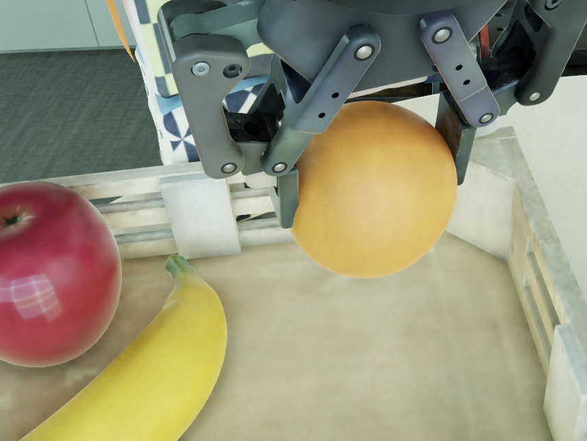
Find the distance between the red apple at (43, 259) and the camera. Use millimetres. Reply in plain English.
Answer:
Estimated at 315 millimeters.
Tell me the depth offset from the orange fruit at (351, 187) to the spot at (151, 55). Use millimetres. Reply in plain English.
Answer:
63 millimeters behind.
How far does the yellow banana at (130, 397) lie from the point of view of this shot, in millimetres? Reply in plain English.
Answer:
It's 293 millimeters away.
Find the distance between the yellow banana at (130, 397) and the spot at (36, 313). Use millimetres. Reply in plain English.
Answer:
That's roughly 56 millimeters.
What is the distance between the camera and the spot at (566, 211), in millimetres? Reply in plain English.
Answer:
About 410 millimeters from the camera.
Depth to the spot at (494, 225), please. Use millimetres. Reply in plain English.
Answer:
The camera is 372 millimeters from the spot at (494, 225).
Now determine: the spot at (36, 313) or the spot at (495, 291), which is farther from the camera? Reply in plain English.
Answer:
It would be the spot at (495, 291).
